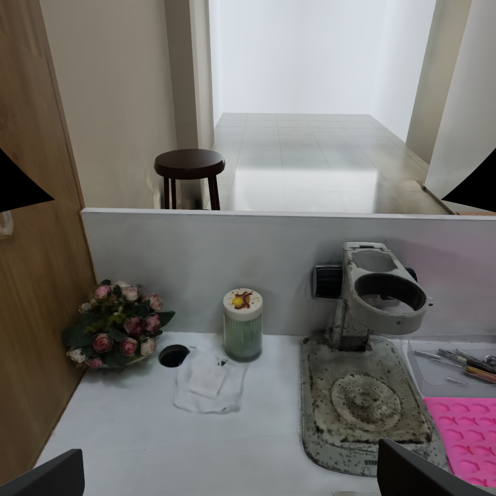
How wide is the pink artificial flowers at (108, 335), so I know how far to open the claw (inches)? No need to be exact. 5 in.
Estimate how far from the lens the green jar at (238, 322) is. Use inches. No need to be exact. 23 in.
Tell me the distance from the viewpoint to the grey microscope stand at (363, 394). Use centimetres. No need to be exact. 56 cm.
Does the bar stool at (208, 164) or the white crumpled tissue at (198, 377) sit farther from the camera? The bar stool.
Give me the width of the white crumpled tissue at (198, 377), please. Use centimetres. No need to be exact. 11 cm.
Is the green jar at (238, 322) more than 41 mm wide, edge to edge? Yes.
